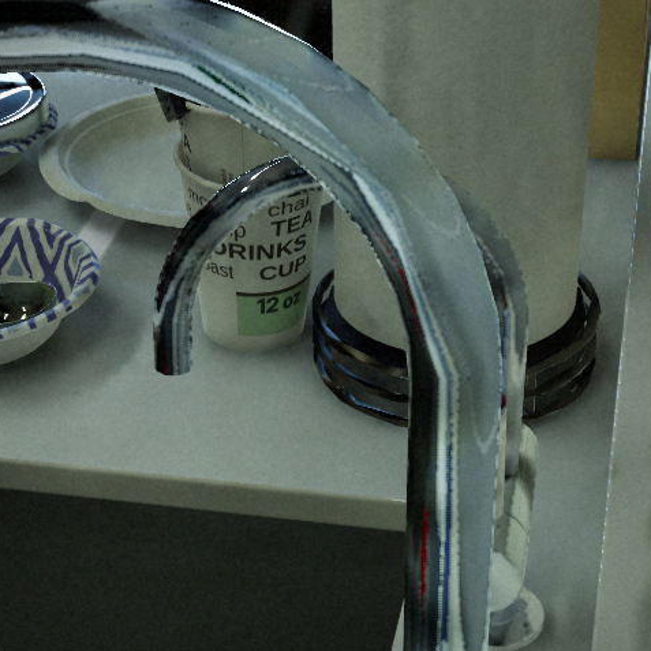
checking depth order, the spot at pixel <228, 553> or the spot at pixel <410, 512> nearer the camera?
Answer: The spot at pixel <410, 512>.
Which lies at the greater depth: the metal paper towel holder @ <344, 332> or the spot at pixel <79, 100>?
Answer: The spot at pixel <79, 100>.
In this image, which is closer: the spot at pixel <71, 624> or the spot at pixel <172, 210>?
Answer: The spot at pixel <71, 624>.
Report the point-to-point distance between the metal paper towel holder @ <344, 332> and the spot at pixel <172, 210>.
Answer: 24.1cm.
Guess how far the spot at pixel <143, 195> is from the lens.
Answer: 117.8cm.
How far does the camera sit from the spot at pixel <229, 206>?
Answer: 68.8cm.
